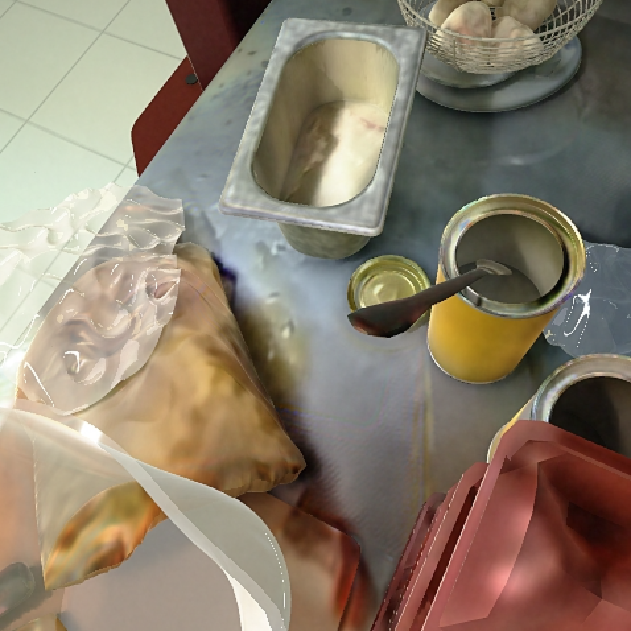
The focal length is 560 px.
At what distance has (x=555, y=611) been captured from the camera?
9.6 cm

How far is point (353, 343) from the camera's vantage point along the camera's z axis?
42.7 cm

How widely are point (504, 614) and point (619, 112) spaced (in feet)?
1.64

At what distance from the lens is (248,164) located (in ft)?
1.26

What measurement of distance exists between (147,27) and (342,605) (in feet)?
6.29

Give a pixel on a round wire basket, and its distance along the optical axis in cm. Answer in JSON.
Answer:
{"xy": [436, 53], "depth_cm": 44.5}

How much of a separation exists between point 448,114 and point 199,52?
636 mm

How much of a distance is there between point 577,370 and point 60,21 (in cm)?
213.6

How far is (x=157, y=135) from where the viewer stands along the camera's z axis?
119.7 cm

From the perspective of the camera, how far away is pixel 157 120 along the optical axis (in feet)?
3.98

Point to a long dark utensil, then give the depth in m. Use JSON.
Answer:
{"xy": [386, 317], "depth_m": 0.175}

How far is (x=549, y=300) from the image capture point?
0.922 ft

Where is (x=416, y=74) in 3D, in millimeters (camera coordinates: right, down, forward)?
(71, -170, 396)

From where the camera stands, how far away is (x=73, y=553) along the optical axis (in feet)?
1.14

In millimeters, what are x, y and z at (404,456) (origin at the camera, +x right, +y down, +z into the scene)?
(62, 98, 390)

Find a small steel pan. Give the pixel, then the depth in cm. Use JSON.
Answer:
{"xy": [337, 103], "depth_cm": 47.3}

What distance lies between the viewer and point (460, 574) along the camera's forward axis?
99mm

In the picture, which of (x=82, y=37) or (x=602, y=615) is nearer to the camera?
(x=602, y=615)

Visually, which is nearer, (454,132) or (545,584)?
(545,584)

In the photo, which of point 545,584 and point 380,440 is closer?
point 545,584
